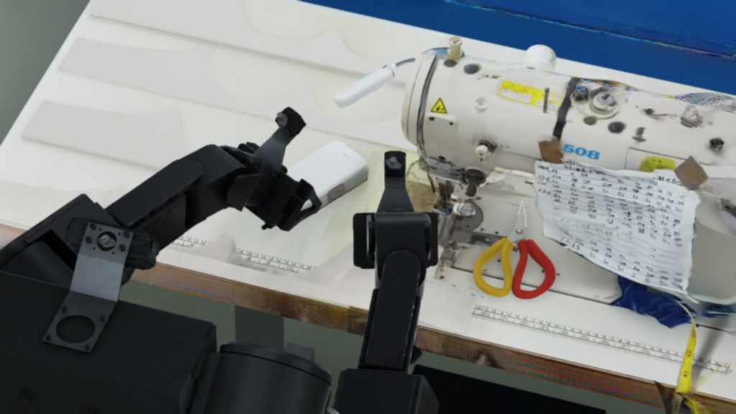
the spot at pixel column 427, row 386 z distance from camera - 3.35 m
depth to the white fabric strip near column 94, row 57 - 3.98 m
d(the white fabric strip near column 94, row 57, the white lamp near column 346, row 102) - 0.45 m
the paper sheet near column 643, row 240 distance from the spot at pixel column 648, row 31 - 0.83 m
